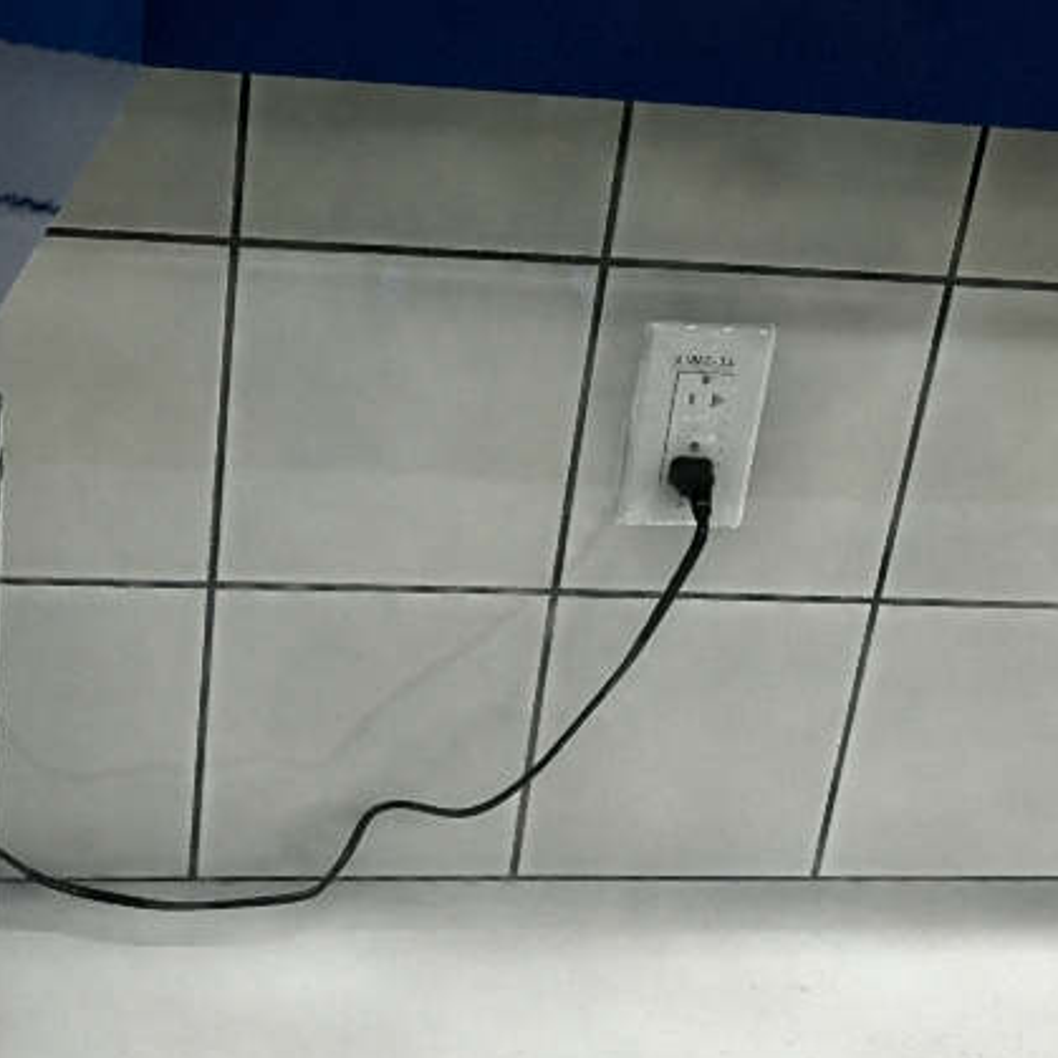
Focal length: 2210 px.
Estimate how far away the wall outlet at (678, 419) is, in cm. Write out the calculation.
Physical size ≈ 7.6 cm
Edges: (631, 412), (756, 433)
Size in pixels = √((756 − 631)² + (433 − 412)²) = 127 px
Depth = focal length × physical size / size in pixels = 2210 × 7.6 / 127 = 132.3 cm
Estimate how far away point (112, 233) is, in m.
1.147
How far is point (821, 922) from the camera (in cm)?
139.5
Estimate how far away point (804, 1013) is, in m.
1.308
